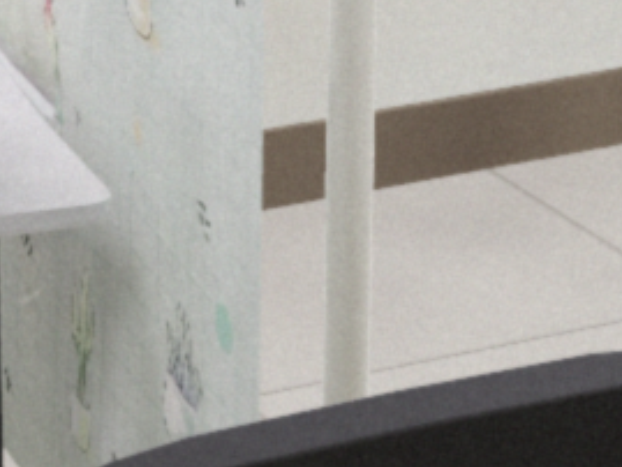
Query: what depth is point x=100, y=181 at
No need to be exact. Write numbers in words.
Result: Three hundred six centimetres
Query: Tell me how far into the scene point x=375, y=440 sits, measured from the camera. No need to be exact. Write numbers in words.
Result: One hundred seventy-six centimetres
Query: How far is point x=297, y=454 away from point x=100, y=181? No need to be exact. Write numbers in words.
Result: One hundred thirty-four centimetres
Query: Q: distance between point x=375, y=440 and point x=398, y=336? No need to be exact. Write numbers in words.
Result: Two hundred ninety-two centimetres
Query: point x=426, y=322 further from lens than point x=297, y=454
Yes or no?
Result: Yes
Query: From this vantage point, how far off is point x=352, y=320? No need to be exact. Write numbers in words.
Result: Two hundred eighty-one centimetres
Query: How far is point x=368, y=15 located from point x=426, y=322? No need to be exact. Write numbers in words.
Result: Two hundred centimetres
